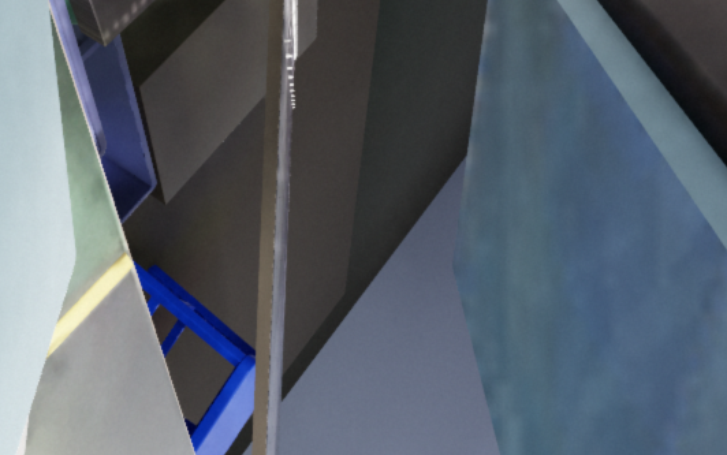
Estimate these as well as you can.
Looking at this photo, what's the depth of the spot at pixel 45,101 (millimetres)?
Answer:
around 63 millimetres
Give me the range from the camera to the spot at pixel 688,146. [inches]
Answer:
around 1.5 inches
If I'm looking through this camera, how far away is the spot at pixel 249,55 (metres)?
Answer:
around 1.844 metres
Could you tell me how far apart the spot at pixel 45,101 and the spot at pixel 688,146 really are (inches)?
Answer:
around 1.7 inches
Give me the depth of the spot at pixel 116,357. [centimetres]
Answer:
around 62.9 centimetres
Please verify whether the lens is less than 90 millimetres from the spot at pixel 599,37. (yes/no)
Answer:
yes
